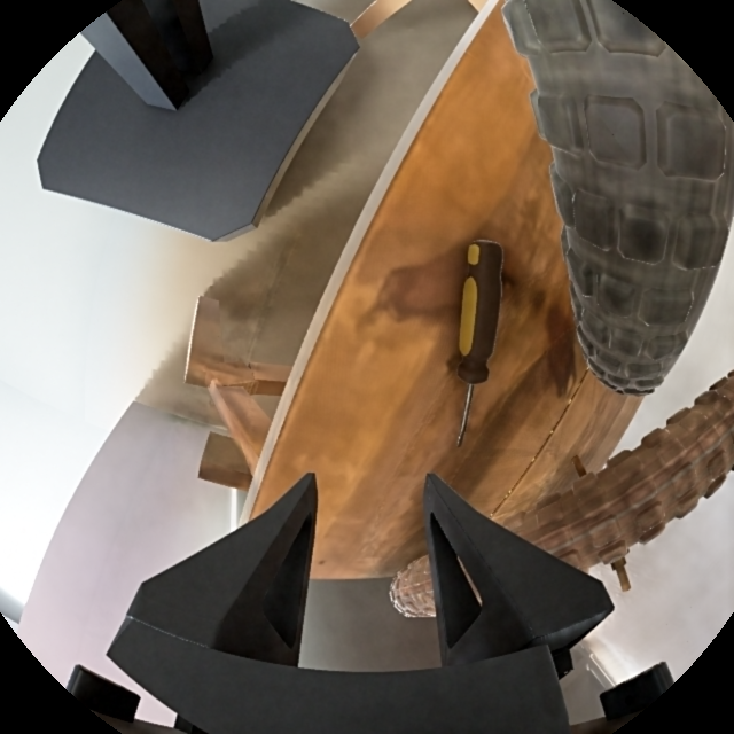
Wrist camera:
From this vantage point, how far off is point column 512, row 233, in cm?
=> about 16.2 centimeters
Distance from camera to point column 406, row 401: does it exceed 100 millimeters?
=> yes
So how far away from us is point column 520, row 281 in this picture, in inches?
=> about 7.0 inches
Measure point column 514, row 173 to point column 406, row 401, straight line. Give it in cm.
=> about 16.1 centimeters
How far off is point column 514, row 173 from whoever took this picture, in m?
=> about 0.146 meters
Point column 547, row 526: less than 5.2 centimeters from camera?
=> no
